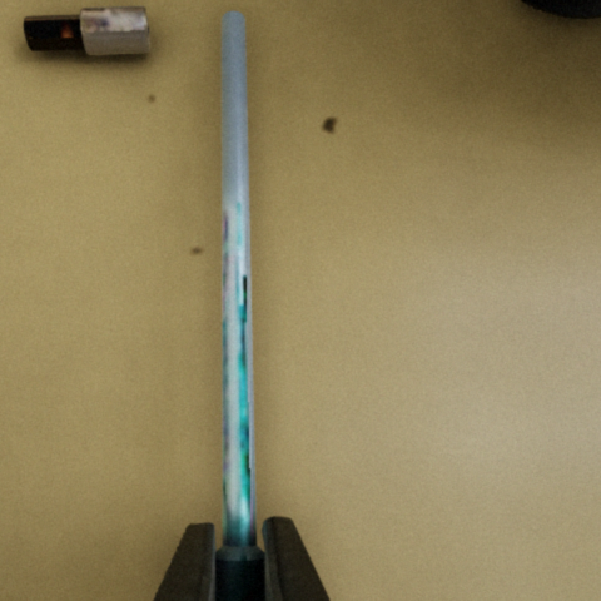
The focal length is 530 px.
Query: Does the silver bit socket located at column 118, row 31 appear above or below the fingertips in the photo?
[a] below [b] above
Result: b
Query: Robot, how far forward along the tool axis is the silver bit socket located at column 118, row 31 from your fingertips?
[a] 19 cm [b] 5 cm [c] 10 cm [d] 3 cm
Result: c
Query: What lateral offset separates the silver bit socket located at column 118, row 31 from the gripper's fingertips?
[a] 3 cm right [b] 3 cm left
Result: b
